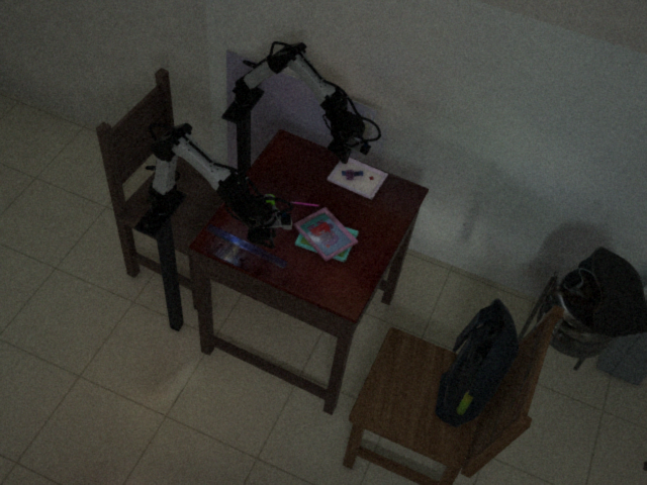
Q: What's the camera's distance to the black backpack at (484, 343)?
A: 48 cm
B: 140 cm
C: 239 cm
D: 82 cm
A: C: 239 cm
Q: What's the camera's distance to the slatted chair at (405, 384)?
A: 91 cm
B: 157 cm
C: 463 cm
D: 270 cm
A: D: 270 cm
Q: What's the camera's distance to the blue ruler at (237, 240)?
A: 260 cm
B: 470 cm
A: A: 260 cm
Q: What's the camera's distance to the motorbike helmet at (602, 267)?
A: 262 cm
B: 460 cm
A: A: 262 cm
